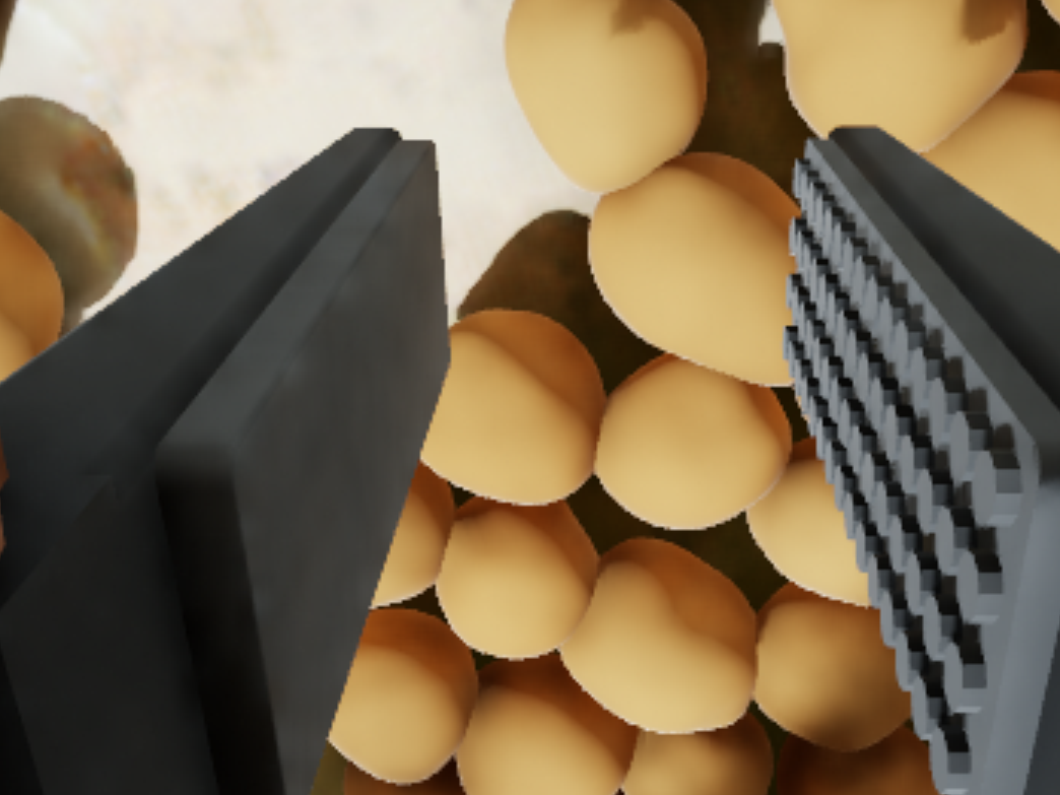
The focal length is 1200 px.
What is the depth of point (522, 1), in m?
0.142
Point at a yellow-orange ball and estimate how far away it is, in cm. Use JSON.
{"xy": [622, 117], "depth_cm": 14.1}
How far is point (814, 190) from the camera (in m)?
0.091
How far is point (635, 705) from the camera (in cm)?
18.1
